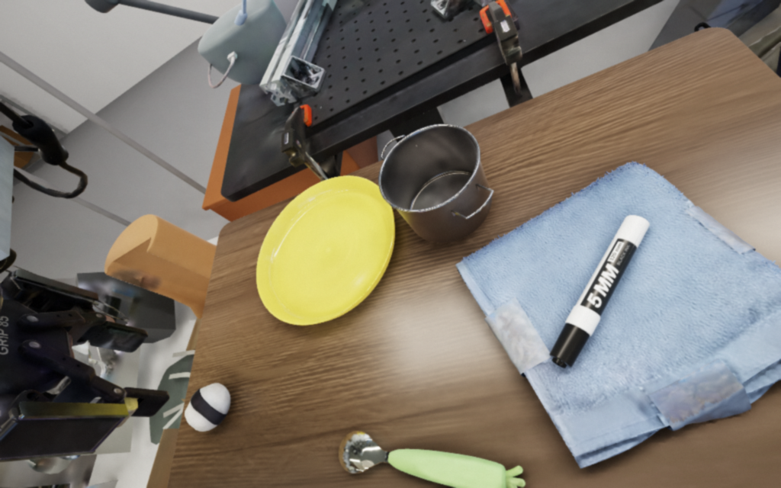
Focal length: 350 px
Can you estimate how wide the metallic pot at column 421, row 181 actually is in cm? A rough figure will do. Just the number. 9
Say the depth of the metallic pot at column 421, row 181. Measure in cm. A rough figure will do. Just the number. 39
